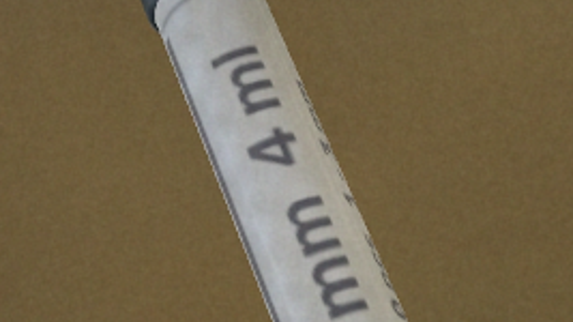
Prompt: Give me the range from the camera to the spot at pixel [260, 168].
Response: 0.21 m

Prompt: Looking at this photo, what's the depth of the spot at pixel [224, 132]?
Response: 0.22 m

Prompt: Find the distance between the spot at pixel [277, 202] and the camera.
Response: 0.21 m

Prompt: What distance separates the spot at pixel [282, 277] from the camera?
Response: 0.20 m

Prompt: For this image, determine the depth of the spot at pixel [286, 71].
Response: 0.22 m

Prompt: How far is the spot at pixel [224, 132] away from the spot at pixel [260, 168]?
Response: 0.01 m

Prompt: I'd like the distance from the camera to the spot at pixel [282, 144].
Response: 0.21 m

